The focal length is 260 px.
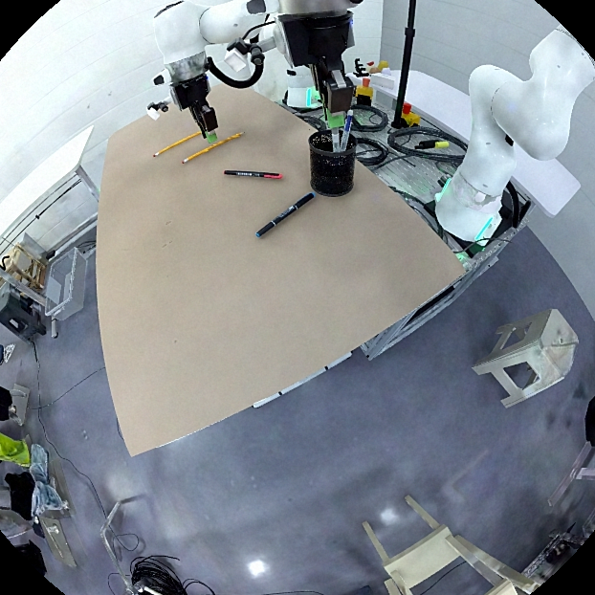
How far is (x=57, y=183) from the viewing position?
27.15 inches

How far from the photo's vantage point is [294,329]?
0.34 meters

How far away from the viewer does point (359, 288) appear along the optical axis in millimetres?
363

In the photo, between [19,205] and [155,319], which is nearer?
[155,319]

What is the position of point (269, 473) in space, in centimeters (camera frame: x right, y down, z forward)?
(-12.7, 79.7, 98.9)

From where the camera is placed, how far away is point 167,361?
0.34 meters

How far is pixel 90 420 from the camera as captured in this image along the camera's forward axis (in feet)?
3.61

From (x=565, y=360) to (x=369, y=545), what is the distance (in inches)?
46.60

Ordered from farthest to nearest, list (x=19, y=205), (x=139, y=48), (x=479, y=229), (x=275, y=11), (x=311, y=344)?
(x=139, y=48), (x=19, y=205), (x=479, y=229), (x=311, y=344), (x=275, y=11)

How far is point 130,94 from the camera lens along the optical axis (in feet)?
4.03

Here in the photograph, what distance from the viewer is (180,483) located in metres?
0.97

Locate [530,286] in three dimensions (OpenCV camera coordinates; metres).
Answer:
(1.586, -0.071, 1.277)

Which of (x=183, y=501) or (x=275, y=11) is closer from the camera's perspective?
(x=275, y=11)

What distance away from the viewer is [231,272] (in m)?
0.39

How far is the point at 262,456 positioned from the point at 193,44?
1408 millimetres

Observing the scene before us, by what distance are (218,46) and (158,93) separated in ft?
1.92

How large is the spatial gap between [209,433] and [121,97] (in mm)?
2303

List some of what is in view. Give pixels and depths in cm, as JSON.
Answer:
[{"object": "pale wooden furniture", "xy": [431, 547], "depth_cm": 52.0}, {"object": "box", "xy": [67, 289], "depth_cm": 152.9}, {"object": "black mesh pen holder", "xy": [324, 172], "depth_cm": 40.2}]
